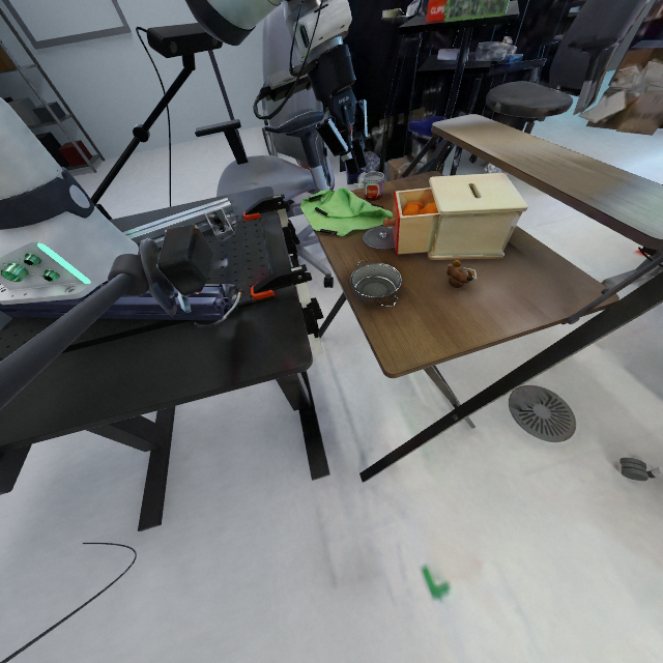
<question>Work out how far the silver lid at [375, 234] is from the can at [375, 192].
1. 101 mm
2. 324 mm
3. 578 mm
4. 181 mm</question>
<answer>4. 181 mm</answer>
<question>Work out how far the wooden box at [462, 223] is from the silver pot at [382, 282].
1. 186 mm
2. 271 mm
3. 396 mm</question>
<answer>1. 186 mm</answer>
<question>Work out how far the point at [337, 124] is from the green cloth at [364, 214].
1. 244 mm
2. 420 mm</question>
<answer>1. 244 mm</answer>
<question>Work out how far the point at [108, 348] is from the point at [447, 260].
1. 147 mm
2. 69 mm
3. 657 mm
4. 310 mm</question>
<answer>3. 657 mm</answer>
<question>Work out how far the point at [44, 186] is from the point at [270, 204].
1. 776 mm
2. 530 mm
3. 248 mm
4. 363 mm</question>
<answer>4. 363 mm</answer>
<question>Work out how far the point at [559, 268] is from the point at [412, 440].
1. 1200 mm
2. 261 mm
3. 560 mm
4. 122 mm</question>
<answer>3. 560 mm</answer>
